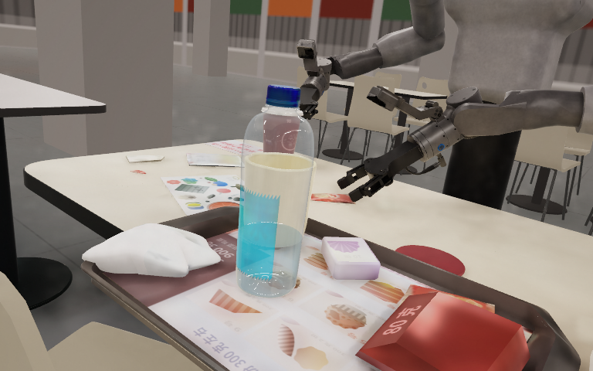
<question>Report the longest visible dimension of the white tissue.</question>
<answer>12.6 cm</answer>
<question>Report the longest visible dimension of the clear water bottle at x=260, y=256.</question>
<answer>18.3 cm</answer>
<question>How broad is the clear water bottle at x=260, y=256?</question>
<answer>6.4 cm</answer>
